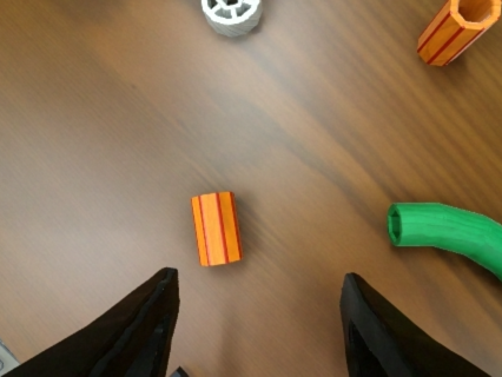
Query: The green curved tube at (437, 230) is how far from the camera? Tell me briefly.
Result: From the lens, the green curved tube at (437, 230) is about 5.7 in away.
Query: From this photo, how wide is the rigatoni at (213, 217)? Tell me briefly.
Result: To fit around the rigatoni at (213, 217), the fingers should spread 0.8 in.
